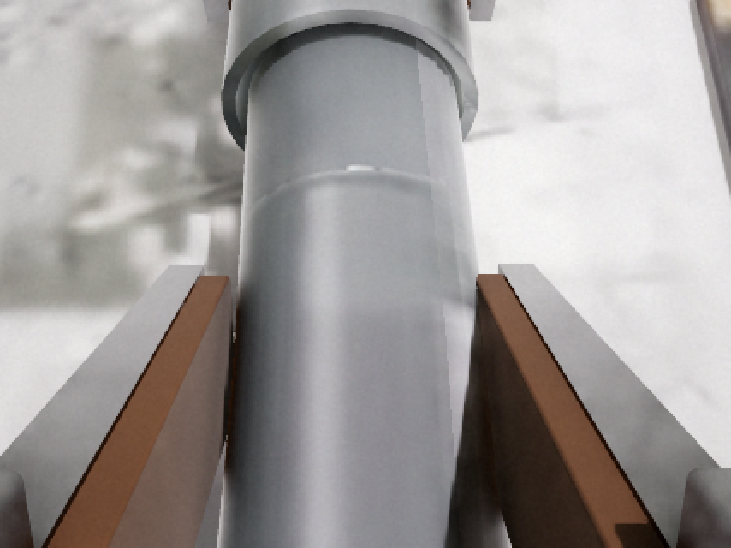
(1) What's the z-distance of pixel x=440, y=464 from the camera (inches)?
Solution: 2.5 inches
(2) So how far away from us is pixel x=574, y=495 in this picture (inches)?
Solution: 1.8 inches
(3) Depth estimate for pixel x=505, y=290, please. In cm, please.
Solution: 7.7 centimetres
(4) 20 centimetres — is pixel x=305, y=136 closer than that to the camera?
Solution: yes
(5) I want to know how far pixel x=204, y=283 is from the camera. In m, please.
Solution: 0.078 metres
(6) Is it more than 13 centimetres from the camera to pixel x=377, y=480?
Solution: no
